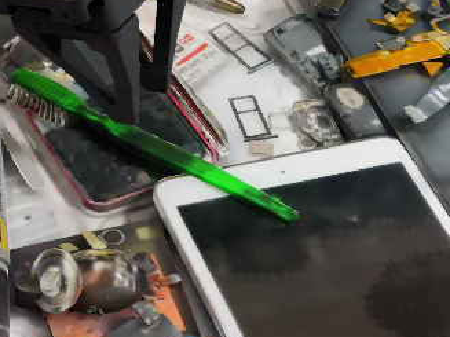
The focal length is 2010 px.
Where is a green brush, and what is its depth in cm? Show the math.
Pixel: (37, 83)
Edge pixels: (11, 80), (294, 222)
Size in the image = √((294 − 11)² + (222 − 80)²) = 317 px
True size ≈ 17.1 cm
Depth = focal length × true size ÷ size in the image = 2010 × 17.1 ÷ 317 = 108.4 cm
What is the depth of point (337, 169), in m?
1.03
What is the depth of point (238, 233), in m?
1.00
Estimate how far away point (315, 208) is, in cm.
101.3
